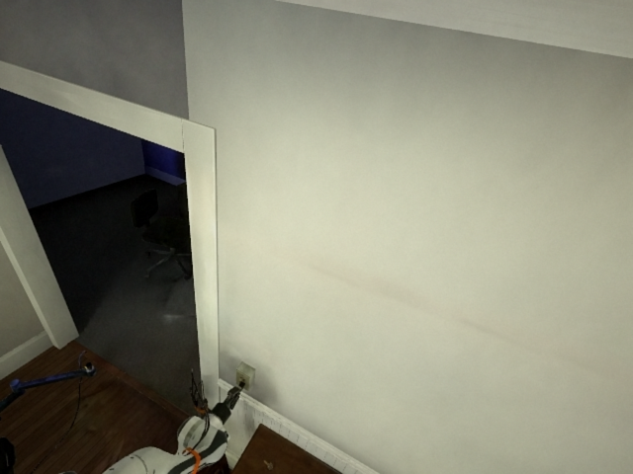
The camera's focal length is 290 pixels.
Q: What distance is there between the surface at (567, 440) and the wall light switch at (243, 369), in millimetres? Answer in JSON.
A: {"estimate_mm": 1143}
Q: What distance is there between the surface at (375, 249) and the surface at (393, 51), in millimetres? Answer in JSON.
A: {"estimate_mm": 457}
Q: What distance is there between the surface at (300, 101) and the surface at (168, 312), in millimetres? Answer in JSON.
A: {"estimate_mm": 2843}
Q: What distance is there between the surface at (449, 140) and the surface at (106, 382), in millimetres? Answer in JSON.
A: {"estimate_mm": 2870}
